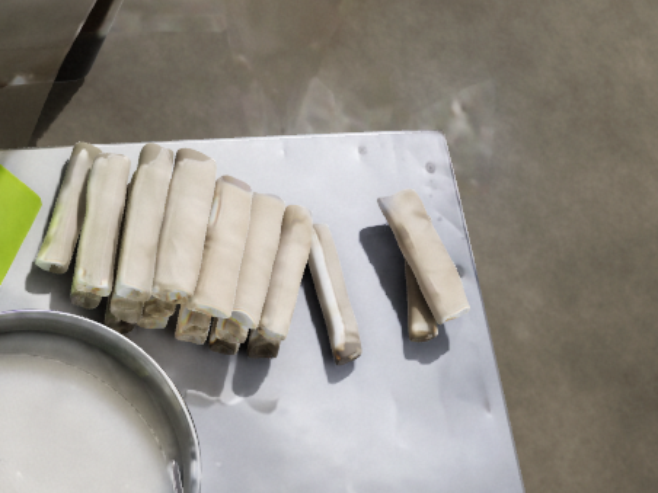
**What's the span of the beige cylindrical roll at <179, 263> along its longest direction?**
0.10 m

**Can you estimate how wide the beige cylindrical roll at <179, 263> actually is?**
0.03 m

